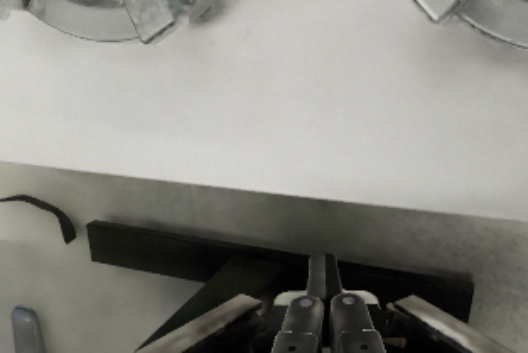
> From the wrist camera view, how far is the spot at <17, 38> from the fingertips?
17.4cm.
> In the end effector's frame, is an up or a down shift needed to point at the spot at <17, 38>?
Up.
